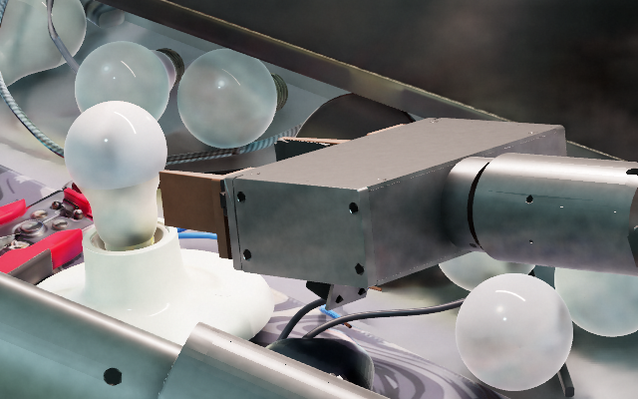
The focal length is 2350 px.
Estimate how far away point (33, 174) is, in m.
1.422
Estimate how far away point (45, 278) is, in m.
1.301
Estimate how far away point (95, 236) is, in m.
1.230
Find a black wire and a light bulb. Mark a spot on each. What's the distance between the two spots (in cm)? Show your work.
Black wire: pixel (455, 305), depth ≈ 120.8 cm
Light bulb: pixel (224, 104), depth ≈ 140.7 cm
Gap across the image ≈ 16.9 cm
Depth gap = 140.7 − 120.8 = 19.9 cm
Total distance = √(gap across the image² + depth gap²) = √(16.9² + 19.9²) = 26.1 cm
